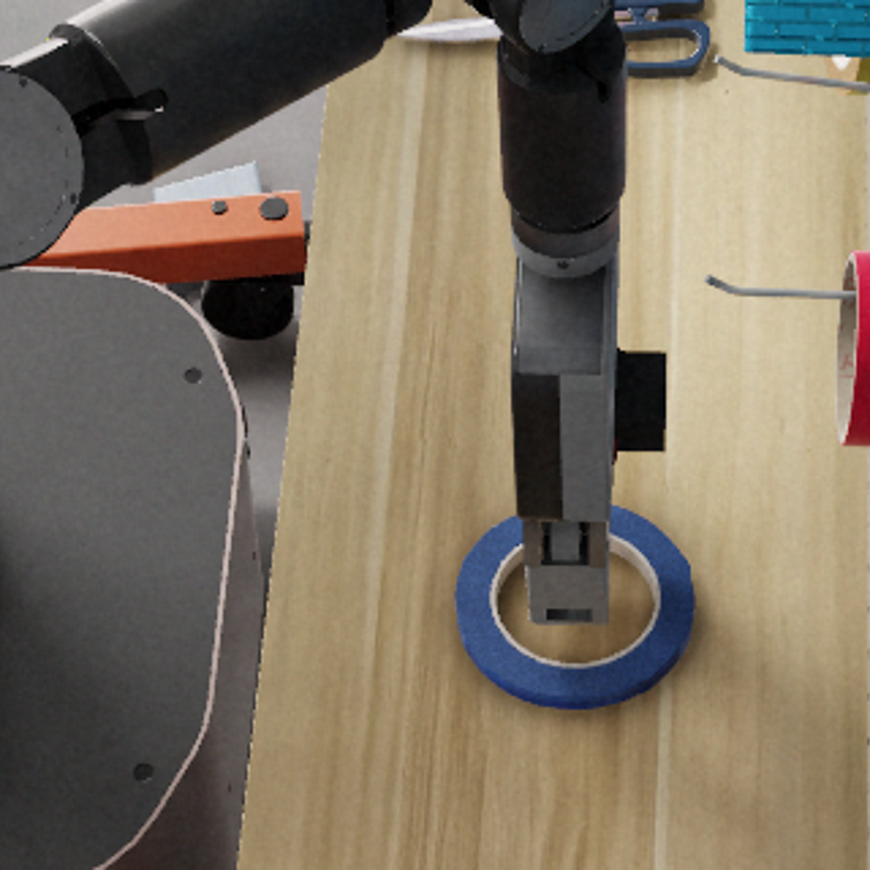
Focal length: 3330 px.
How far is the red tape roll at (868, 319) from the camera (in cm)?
146.9
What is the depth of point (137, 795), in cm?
200.9
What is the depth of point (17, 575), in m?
2.106
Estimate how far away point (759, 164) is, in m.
1.810
